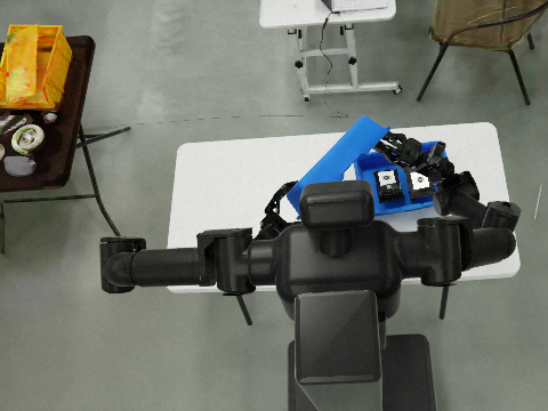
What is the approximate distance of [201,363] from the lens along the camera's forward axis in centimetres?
268.6

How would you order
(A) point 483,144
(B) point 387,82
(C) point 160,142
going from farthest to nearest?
(C) point 160,142 > (B) point 387,82 > (A) point 483,144

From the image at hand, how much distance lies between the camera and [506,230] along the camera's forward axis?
1385 mm

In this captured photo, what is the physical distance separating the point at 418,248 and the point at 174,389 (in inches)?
70.36

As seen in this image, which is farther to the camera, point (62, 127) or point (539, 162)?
point (539, 162)

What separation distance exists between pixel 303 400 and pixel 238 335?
20.95 inches

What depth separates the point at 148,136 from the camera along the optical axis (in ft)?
10.809

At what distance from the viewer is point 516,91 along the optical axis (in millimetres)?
3038

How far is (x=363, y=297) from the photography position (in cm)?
105.2

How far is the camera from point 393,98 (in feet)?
10.315

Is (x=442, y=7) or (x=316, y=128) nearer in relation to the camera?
(x=442, y=7)

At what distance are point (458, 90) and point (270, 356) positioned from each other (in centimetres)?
169.0

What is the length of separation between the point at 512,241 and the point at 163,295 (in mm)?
1885

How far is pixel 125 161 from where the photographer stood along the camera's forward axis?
324.6cm

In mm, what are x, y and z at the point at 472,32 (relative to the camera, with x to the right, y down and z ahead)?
(935, -817, 2744)

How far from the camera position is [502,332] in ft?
8.264

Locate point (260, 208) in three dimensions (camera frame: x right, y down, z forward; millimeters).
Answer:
(-46, 10, 2126)
